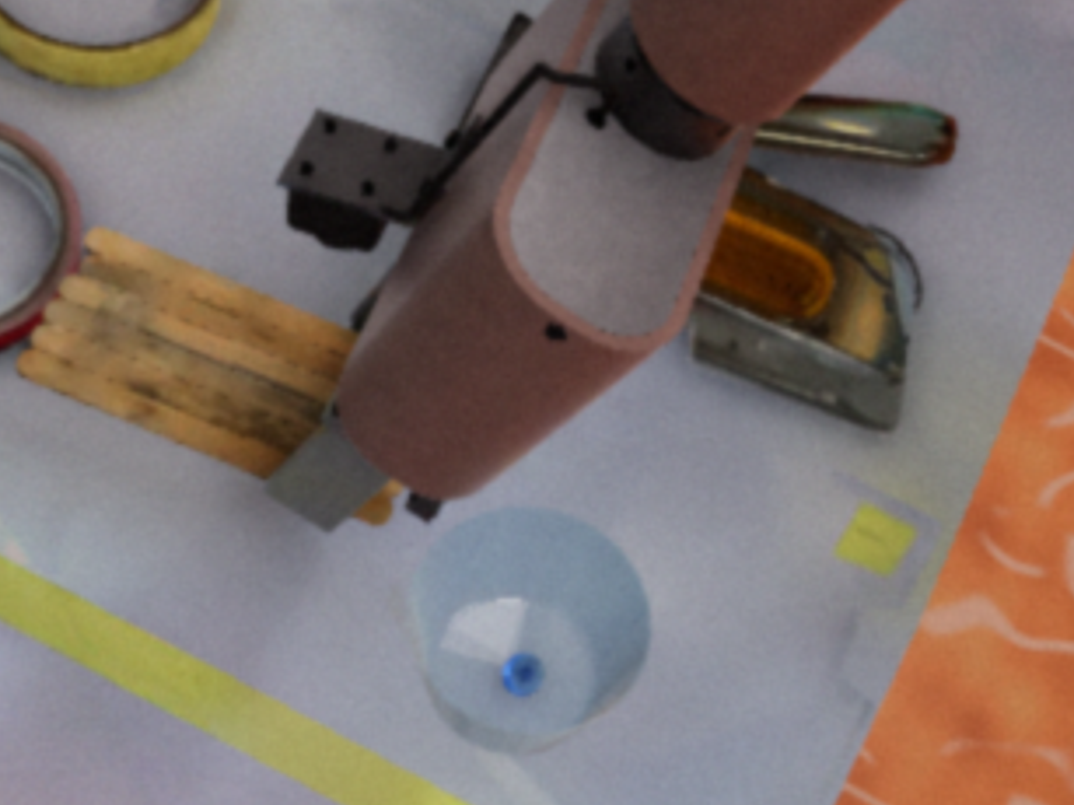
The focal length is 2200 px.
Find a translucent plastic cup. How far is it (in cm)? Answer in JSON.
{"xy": [550, 666], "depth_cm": 64.5}
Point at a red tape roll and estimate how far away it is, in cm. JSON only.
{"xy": [50, 190], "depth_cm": 68.8}
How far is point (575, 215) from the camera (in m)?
0.463
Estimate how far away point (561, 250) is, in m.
0.457
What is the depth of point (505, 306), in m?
0.453
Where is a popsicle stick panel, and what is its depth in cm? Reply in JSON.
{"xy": [250, 390], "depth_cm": 62.2}
